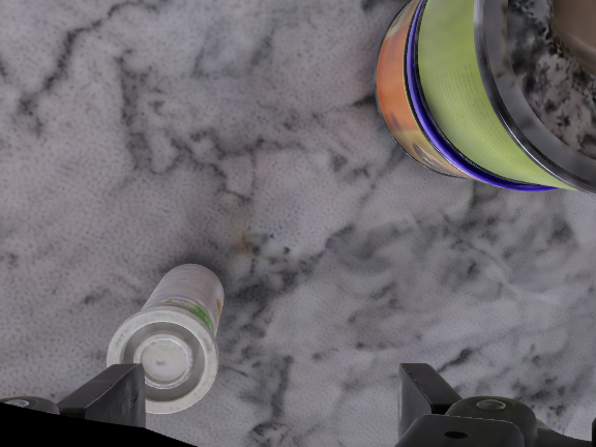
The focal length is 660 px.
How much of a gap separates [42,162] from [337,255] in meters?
0.132

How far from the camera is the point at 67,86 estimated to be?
276 mm

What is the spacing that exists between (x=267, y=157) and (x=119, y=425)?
0.270 metres

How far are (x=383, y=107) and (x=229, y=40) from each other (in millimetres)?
70

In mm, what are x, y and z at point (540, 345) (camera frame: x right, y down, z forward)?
(111, 56, 302)

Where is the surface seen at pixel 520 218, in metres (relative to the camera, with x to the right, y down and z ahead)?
(0.099, -0.002, 0.294)

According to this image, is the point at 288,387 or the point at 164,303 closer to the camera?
the point at 164,303

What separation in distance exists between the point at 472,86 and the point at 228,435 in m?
0.203

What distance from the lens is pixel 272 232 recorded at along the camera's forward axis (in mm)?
288

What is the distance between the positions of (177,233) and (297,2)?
110mm

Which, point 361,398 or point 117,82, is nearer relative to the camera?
point 117,82

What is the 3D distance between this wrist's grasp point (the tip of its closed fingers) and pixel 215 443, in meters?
0.171

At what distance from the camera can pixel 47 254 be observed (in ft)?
0.933

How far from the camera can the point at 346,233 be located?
0.952ft

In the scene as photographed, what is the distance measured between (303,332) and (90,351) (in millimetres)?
94

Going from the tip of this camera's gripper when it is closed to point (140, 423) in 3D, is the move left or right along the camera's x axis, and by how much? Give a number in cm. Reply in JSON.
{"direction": "left", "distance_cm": 2.6}

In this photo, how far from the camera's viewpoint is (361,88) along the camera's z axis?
0.282m

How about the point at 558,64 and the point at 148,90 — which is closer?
the point at 558,64

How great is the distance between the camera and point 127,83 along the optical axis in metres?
0.277

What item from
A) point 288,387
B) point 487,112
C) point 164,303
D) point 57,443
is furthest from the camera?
point 288,387

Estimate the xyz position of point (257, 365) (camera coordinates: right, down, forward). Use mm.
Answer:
(-18, 64, 296)

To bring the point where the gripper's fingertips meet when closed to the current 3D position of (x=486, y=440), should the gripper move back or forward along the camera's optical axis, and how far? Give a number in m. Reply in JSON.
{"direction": "back", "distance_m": 0.078}

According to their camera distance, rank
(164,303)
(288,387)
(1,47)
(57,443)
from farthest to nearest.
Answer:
(288,387) → (1,47) → (164,303) → (57,443)

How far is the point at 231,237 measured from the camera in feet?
0.944

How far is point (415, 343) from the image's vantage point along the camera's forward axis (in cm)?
29.9

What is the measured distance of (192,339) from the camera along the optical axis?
0.207m

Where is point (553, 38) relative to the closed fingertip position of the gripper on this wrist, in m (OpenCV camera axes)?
(0.069, -0.085, 0.021)
